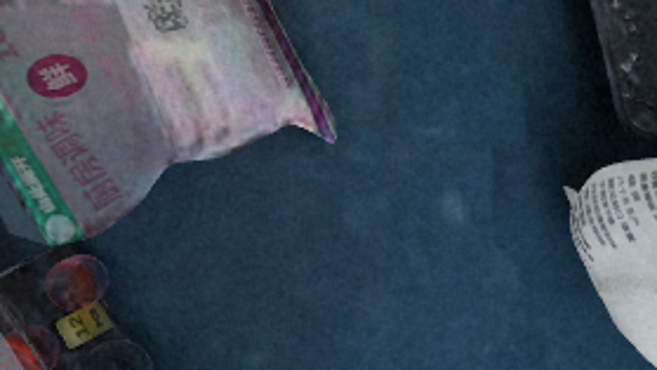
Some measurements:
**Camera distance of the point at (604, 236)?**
It's 0.357 metres away.

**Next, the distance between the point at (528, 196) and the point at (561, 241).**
~0.027 metres

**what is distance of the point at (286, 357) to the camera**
It's about 0.466 metres away.

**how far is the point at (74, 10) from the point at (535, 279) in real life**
I'd say 0.232 metres.

